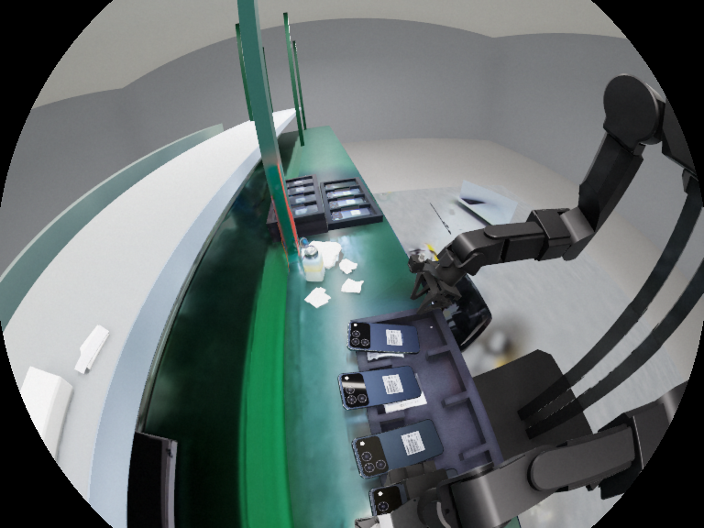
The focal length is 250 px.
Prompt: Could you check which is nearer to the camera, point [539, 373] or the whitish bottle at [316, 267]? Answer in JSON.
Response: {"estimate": "whitish bottle at [316, 267]"}

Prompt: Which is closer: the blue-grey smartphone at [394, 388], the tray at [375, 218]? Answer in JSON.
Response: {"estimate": "blue-grey smartphone"}

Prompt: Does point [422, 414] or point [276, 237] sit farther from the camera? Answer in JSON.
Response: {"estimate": "point [276, 237]"}

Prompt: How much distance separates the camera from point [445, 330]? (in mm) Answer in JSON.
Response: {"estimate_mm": 521}

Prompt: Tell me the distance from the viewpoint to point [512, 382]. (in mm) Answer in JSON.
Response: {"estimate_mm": 828}

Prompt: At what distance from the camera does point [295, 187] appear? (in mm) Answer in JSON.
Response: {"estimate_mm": 1183}

